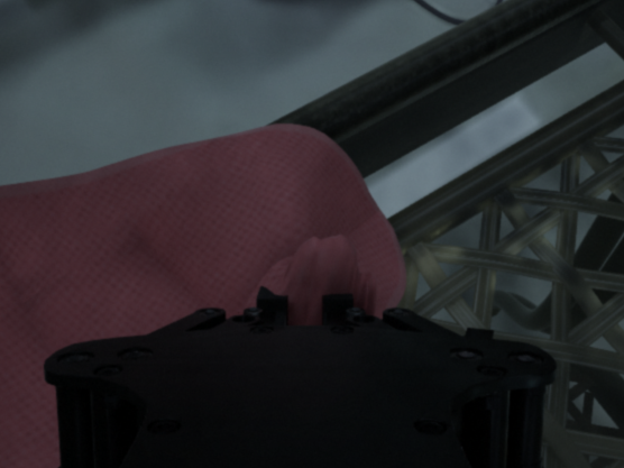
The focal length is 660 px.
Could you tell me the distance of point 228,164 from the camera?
210 millimetres

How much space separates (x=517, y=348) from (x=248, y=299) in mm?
81

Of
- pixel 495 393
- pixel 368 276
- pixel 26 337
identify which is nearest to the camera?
pixel 495 393

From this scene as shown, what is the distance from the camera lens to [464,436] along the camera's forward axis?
11.9 centimetres

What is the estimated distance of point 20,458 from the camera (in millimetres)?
174

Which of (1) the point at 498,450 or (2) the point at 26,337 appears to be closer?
(1) the point at 498,450

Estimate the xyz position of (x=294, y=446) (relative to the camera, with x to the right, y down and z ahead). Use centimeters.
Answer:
(-0.2, 2.8, 8.6)

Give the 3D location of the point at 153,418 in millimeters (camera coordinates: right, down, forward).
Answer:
(-23, 26, 94)

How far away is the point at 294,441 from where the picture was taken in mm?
87

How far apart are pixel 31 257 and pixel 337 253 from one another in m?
0.103

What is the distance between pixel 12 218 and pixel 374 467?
169 millimetres

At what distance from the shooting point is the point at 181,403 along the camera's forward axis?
99 mm

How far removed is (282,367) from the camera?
4.45 inches

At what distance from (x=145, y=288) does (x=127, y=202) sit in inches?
1.10

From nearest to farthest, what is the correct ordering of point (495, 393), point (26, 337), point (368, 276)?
point (495, 393), point (368, 276), point (26, 337)

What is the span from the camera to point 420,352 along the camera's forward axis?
0.393 ft

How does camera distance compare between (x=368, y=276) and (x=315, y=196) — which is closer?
(x=368, y=276)

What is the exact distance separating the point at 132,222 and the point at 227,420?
0.415ft

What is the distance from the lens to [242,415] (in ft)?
0.311

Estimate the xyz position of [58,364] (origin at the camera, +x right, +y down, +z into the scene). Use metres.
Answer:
(-0.044, 0.023, 0.114)

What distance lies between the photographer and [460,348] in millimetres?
123
